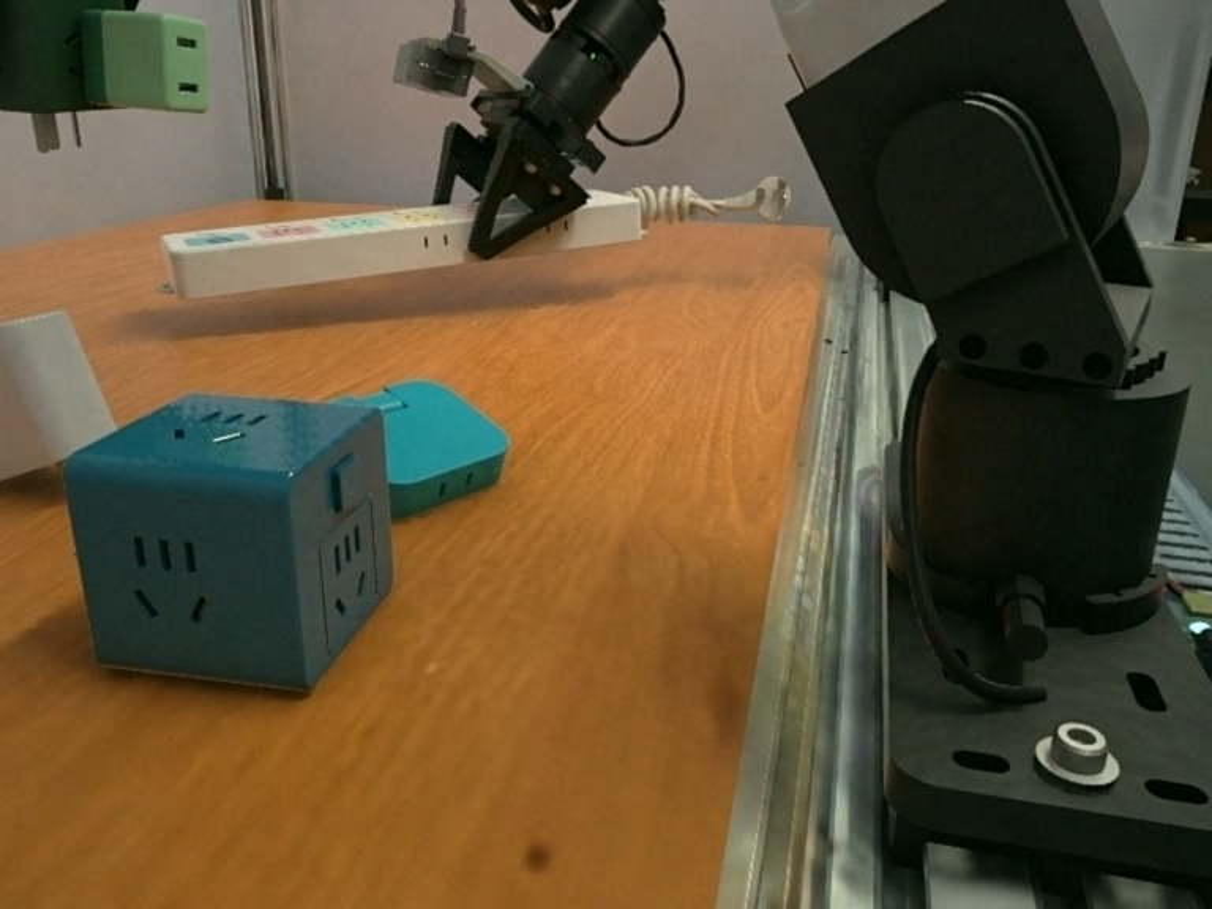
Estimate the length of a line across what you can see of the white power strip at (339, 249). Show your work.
True size ≈ 17.9 cm
Opposite edges: (166, 268), (470, 235)
Size in pixels = √((470 - 166)² + (268 - 235)²) = 306 px
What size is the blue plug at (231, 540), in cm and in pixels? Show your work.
True size ≈ 8.5 cm
Opposite edges: (71, 528), (392, 552)
Size in pixels = √((392 - 71)² + (552 - 528)²) = 322 px
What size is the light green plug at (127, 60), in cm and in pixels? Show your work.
True size ≈ 5.0 cm
Opposite edges: (83, 58), (206, 64)
Size in pixels = √((206 - 83)² + (64 - 58)²) = 123 px
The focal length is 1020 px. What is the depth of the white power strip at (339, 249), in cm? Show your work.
Depth = focal length × true size / size in pixels = 1020 × 17.9 / 306 = 59.7 cm
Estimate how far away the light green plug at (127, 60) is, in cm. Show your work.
Depth = focal length × true size / size in pixels = 1020 × 5.0 / 123 = 41.5 cm
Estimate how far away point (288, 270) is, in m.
0.599
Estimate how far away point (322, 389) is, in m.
0.507
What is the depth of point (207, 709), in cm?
25.2
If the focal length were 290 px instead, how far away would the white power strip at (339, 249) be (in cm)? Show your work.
Depth = focal length × true size / size in pixels = 290 × 17.9 / 306 = 17.0 cm
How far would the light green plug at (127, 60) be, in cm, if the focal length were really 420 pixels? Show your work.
Depth = focal length × true size / size in pixels = 420 × 5.0 / 123 = 17.1 cm
